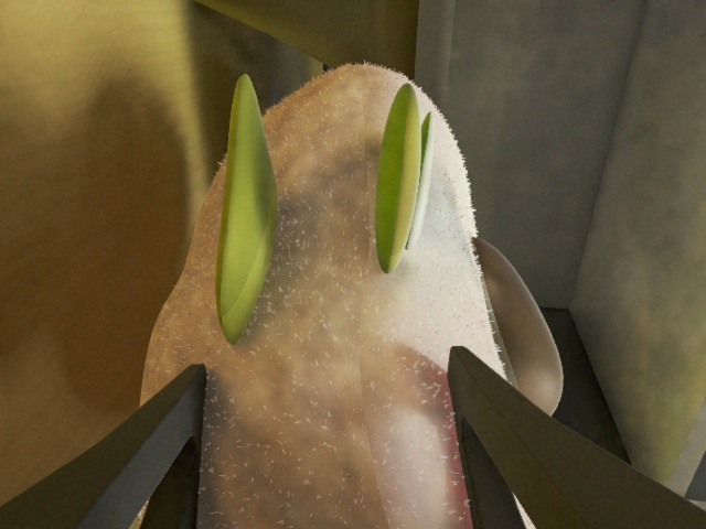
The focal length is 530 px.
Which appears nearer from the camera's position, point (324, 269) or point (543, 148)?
point (324, 269)

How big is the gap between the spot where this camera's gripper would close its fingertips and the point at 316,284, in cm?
2.2

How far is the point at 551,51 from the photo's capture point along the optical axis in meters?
0.502

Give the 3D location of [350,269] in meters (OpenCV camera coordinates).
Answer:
(-0.001, 0.001, 0.128)

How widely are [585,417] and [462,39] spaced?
1.208 feet

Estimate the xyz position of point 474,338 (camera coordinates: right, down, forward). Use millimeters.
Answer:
(31, 19, 137)

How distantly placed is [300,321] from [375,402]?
0.99 inches

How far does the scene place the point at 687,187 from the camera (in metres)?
0.375

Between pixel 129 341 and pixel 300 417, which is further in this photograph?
pixel 129 341

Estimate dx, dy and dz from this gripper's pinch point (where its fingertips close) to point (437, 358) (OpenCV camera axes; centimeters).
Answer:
(2.4, -0.4, 0.2)

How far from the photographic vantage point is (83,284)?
197mm

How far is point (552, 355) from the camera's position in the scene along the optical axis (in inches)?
6.39

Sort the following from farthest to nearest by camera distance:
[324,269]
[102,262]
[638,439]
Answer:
1. [638,439]
2. [102,262]
3. [324,269]

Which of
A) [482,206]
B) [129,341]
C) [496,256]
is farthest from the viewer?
[482,206]

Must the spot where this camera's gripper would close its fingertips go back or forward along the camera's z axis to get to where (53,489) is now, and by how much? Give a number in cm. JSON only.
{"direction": "back", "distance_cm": 4.8}

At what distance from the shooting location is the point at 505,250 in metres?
0.606

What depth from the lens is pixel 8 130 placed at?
6.14 inches

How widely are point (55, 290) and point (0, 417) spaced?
4.3 cm

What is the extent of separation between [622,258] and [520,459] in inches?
18.33

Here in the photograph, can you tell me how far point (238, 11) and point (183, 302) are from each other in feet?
0.611

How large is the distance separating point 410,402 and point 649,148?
43.1 centimetres

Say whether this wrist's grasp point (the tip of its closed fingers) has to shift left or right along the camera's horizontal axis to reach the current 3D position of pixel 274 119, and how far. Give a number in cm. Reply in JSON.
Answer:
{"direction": "left", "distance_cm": 2.1}

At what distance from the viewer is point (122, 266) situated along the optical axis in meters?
0.223

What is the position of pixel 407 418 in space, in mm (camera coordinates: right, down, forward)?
(10, 29, 102)

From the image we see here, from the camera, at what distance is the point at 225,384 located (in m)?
0.110

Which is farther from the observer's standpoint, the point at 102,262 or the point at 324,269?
the point at 102,262

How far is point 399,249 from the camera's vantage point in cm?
11.7
